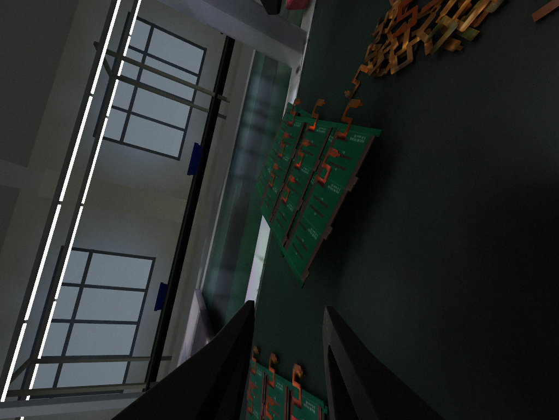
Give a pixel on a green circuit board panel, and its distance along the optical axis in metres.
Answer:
[350,157], 0.158 metres

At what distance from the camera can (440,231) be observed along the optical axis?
120 millimetres

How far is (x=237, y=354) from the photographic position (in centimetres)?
7.3

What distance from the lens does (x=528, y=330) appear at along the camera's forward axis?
85mm

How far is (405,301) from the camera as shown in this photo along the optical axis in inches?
5.07

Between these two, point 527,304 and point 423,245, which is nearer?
point 527,304

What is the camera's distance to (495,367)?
3.57 inches

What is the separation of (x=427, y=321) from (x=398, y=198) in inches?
2.72

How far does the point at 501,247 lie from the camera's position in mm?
97

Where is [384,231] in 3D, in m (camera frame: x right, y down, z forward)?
(0.067, 0.014, 0.152)

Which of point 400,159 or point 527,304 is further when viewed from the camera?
point 400,159

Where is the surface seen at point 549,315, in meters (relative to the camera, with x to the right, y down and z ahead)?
(0.092, 0.036, 0.081)

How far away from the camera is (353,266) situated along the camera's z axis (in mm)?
170

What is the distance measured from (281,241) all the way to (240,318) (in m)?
0.134

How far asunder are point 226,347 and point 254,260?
28.6 centimetres

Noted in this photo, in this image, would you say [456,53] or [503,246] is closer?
[503,246]

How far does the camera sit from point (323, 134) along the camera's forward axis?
194mm

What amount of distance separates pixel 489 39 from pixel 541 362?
142mm

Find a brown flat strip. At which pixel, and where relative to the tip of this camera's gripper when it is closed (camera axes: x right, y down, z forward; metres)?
[541, 11], offset (0.106, -0.128, -0.005)
